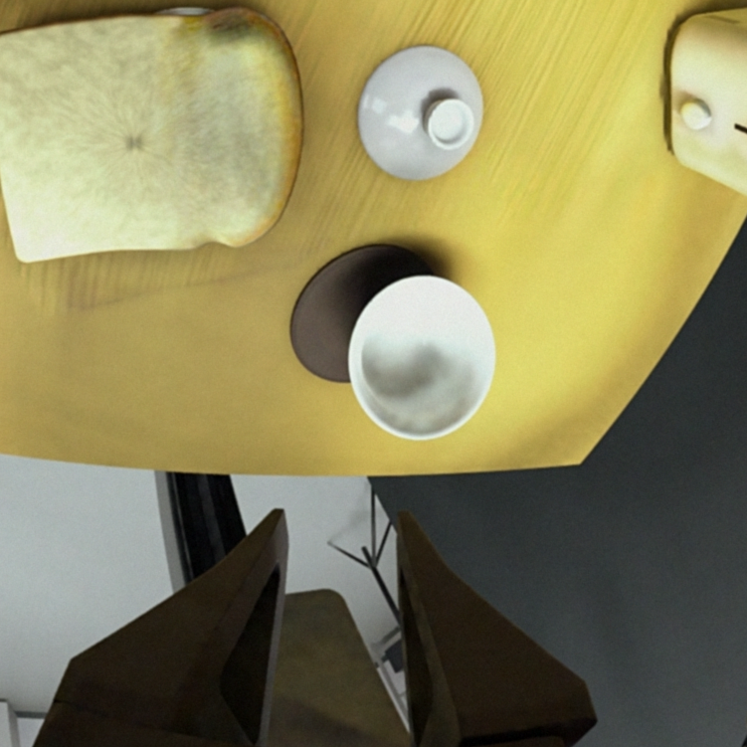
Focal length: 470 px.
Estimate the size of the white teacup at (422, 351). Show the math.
Real span ≈ 8.8 cm
Edge pixels: (422, 275), (422, 439)
Span in the image = 439 - 275 = 164 px
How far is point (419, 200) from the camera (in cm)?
25.4
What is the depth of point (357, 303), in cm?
27.4
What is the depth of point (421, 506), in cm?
140.6
